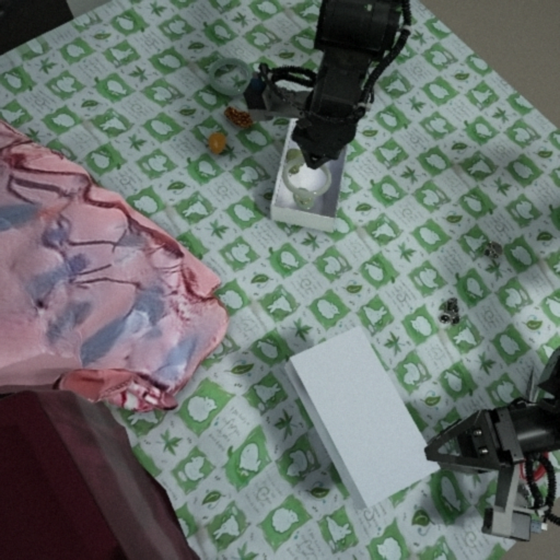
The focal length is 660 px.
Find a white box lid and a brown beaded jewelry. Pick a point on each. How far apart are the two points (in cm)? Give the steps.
White box lid: at (353, 424), depth ≈ 75.6 cm
Brown beaded jewelry: at (237, 117), depth ≈ 103.6 cm
Difference across the image ≈ 44.7 cm
Depth difference = 103.6 - 75.6 = 28.0 cm
Distance = √(difference across the image² + depth difference²) = √(44.7² + 28.0²) = 52.7 cm
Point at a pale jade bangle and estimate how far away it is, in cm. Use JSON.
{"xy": [327, 185], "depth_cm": 91.8}
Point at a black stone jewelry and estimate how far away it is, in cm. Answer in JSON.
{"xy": [446, 317], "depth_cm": 94.7}
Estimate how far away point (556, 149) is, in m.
1.07
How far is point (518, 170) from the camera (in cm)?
105.3
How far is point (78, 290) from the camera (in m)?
0.91
